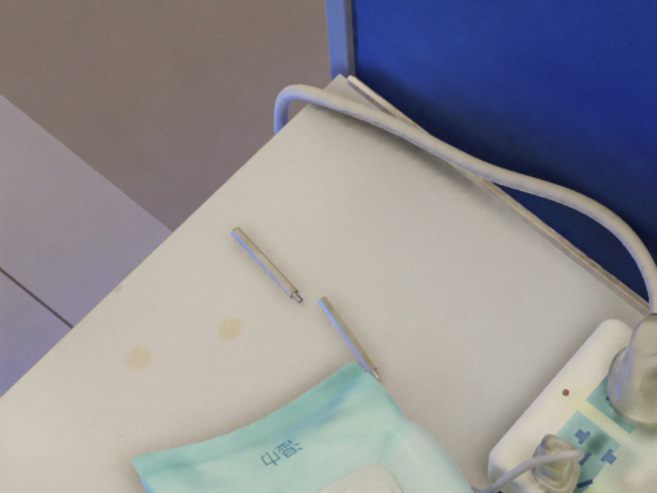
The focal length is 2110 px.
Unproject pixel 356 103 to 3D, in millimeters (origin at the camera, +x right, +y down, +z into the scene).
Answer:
(14, -71, 1043)

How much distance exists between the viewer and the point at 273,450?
3.092ft

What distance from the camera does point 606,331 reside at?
0.967m

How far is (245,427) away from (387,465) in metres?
0.073

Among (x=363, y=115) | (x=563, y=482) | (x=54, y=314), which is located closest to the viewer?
(x=563, y=482)

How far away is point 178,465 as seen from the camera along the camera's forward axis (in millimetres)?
946

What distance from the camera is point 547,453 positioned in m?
0.896

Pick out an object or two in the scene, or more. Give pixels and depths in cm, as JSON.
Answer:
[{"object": "hexagonal rod", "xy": [346, 332], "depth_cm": 100.1}]

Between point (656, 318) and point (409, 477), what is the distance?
12.9cm

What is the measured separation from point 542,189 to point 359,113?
0.111m

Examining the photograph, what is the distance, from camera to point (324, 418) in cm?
94.6

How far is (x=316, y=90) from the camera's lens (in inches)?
41.51

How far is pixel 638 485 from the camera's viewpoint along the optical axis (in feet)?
3.052

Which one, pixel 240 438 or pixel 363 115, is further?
pixel 363 115

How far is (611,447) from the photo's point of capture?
939mm

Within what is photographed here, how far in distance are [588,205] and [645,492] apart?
0.133 m

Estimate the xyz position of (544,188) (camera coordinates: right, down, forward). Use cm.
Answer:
(10.0, -2.7, 97.9)
